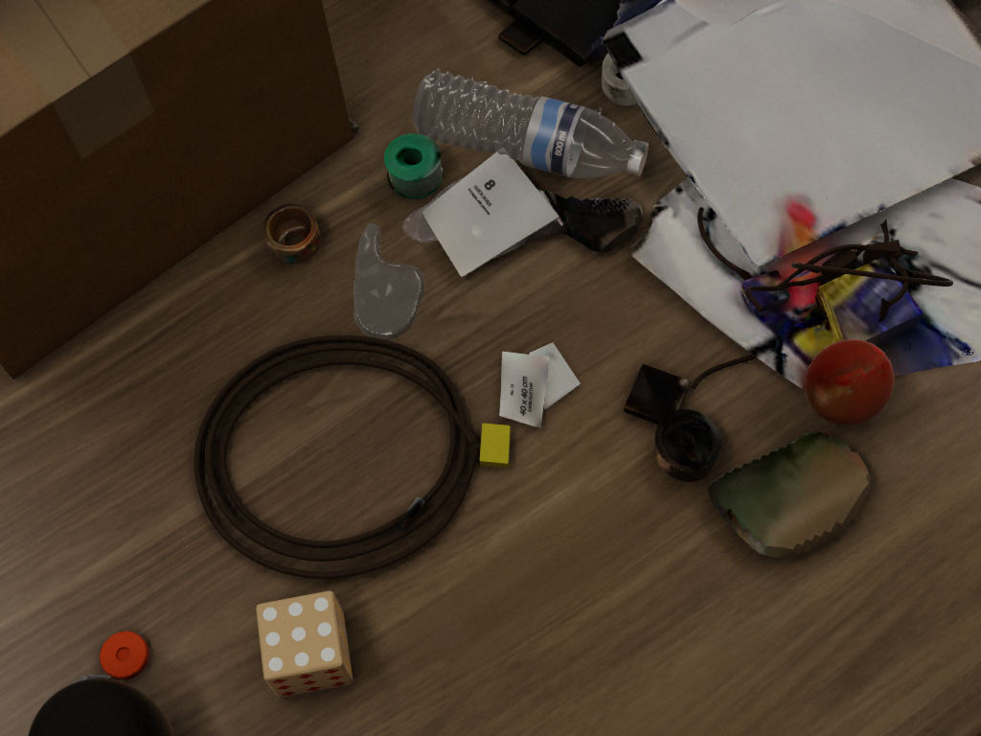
**Question:** What width must the gripper clear to close on the white paper booklet at pixel column 520, row 211?
**Answer:** Probably around 0.3ft.

**Question:** Now find how far the coiled brown cable at pixel column 406, row 525 is from the translucent grey blob at pixel column 382, row 295.
**Answer:** Estimated: 0.7ft.

**Question:** In the actual world, the white paper booklet at pixel column 520, row 211 is how far from the clear plastic water bottle at pixel column 444, row 102?
**Answer:** roughly 0.4ft

